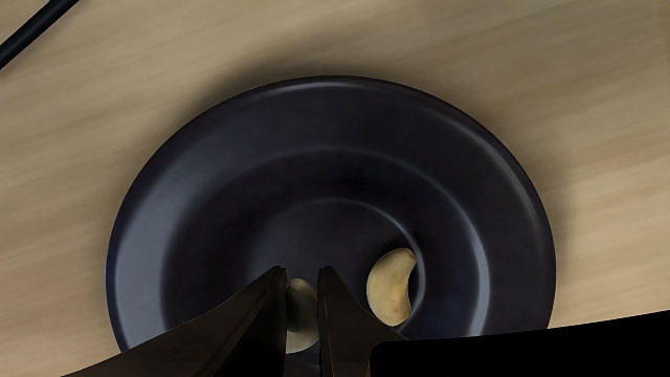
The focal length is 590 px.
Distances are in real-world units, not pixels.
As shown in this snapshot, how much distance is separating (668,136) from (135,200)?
132mm

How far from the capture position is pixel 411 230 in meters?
0.150

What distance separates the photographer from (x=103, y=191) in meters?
0.156

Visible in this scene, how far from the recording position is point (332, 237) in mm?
152

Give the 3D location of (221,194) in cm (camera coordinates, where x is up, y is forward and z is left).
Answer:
(-0.1, 13.7, 2.6)

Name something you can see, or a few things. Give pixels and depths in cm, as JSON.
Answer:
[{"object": "cashew", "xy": [388, 310], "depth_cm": 14.8}]

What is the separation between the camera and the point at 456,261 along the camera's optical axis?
0.145 m

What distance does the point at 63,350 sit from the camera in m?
0.171

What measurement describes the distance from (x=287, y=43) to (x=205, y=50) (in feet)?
0.066

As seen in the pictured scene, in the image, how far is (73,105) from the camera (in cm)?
14.9

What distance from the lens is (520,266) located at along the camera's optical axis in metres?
0.141

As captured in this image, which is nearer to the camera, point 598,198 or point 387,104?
point 387,104

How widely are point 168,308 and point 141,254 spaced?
0.015 m

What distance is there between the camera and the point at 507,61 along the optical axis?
0.144 metres

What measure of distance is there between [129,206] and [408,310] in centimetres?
7.3

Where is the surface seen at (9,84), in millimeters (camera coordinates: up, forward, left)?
(26, 147, 81)

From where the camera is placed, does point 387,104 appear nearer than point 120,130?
Yes

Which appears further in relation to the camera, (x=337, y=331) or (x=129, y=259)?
(x=129, y=259)
